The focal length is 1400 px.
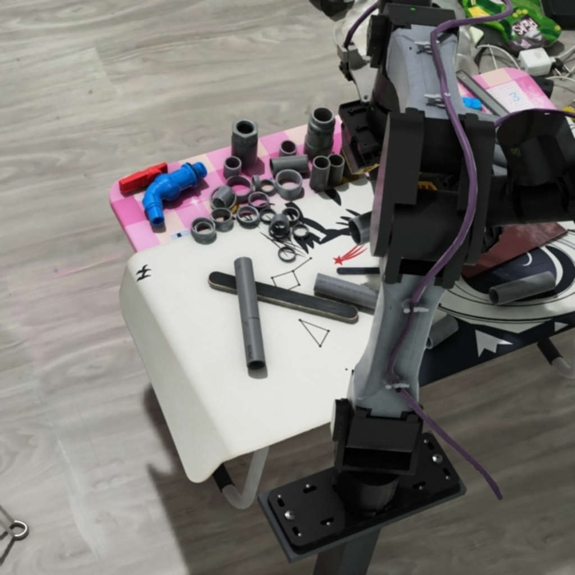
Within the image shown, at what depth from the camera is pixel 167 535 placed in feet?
5.78

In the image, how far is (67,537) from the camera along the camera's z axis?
174.7 cm

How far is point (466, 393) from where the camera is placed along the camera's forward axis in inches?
76.09

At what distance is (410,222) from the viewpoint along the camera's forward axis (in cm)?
118.3

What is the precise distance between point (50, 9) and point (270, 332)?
0.96 m

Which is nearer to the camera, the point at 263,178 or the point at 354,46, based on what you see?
the point at 354,46

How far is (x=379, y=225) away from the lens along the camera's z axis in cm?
118.1

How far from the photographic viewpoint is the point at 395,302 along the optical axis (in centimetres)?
124.8

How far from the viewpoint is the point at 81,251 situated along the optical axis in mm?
2021

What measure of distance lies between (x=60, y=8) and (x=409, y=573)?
1132 millimetres

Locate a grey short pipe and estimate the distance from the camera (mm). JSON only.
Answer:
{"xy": [433, 340], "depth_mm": 1588}

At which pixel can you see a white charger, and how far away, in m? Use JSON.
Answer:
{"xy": [533, 61], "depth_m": 2.314}

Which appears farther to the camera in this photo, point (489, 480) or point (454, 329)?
point (454, 329)

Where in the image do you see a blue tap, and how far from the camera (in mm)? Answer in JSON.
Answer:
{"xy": [188, 177], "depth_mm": 1694}

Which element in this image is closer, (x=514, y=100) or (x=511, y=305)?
(x=511, y=305)

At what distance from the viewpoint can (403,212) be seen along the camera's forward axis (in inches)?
46.59

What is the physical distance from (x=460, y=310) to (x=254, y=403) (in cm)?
28.2

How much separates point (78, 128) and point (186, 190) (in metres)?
0.51

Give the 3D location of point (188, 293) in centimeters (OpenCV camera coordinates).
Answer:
(-11.4, 0.7, 161.6)

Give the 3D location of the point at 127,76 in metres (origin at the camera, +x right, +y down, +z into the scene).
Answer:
(-0.257, -0.339, 2.245)
